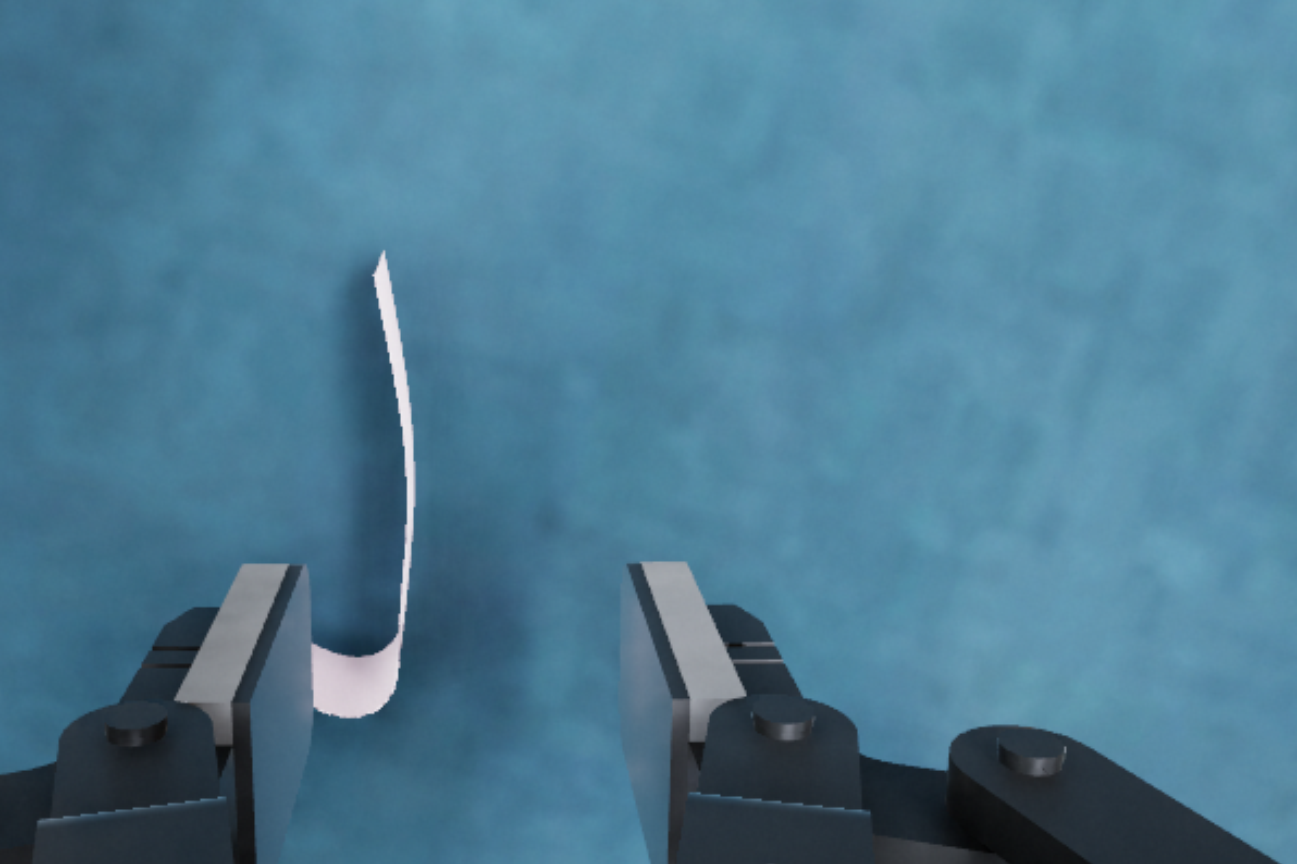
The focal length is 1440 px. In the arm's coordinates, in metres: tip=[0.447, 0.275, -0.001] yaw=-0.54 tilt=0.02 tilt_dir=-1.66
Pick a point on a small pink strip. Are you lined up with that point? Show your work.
Small pink strip: pixel (344, 677)
Spot straight below the gripper: (466, 507)
Offset right in the picture ≈ -0.017 m
Offset up in the picture ≈ -0.023 m
Picture right, in the arm's axes = (cos(yaw), sin(yaw)) = (cos(-0.54), sin(-0.54)) = (0.858, -0.514)
Picture up, in the arm's axes = (-sin(yaw), cos(yaw)) = (0.514, 0.858)
Move = offset right × picture right + offset up × picture up = -0.017 × (0.858, -0.514) + (-0.023) × (0.514, 0.858) = (-0.026, -0.011) m
Target = tip + move = (0.447, 0.275) + (-0.026, -0.011) = (0.421, 0.264) m
Length of the move = √((-0.026)² + (-0.011)²) = 0.028 m
Lined up (within 0.02 m)? 0.028 ≥ 0.02, so no
